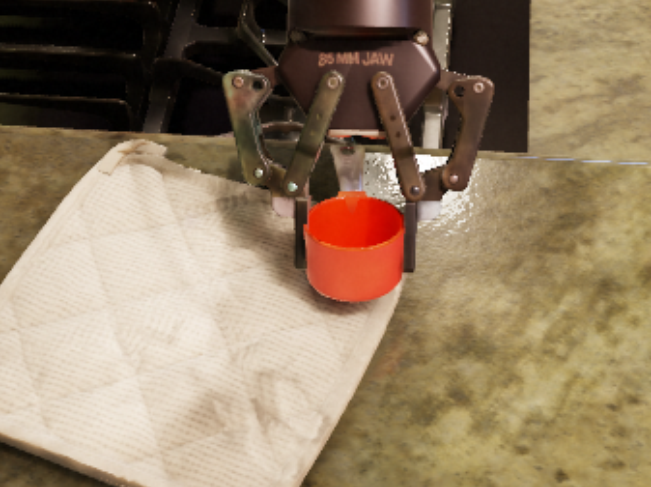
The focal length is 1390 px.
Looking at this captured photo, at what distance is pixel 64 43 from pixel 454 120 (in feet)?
1.099

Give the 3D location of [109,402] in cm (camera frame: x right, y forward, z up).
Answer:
(-10.8, 70.2, -8.0)

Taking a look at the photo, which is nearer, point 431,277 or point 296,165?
point 296,165

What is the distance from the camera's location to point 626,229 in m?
0.783

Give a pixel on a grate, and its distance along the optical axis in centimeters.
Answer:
[22, 2], 112.1 centimeters

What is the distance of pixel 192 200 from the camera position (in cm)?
79.1

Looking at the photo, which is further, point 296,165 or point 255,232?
point 255,232

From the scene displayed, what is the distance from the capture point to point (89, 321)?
737 millimetres

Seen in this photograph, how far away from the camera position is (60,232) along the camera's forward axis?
0.781 metres

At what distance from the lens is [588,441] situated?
2.271 feet

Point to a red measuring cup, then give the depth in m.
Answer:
[350, 227], 0.753 m

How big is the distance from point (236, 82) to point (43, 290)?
0.512 feet

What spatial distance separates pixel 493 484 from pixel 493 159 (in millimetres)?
221

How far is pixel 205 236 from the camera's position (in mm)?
773

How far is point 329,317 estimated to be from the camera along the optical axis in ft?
2.413

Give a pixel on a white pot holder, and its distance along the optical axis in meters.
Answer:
(124,285), 0.753 meters

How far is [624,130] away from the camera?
1074 mm

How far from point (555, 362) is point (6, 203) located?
12.89 inches

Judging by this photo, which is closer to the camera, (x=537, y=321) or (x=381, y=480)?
(x=381, y=480)

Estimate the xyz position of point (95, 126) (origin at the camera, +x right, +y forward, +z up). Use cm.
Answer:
(-18.0, 109.6, 9.2)
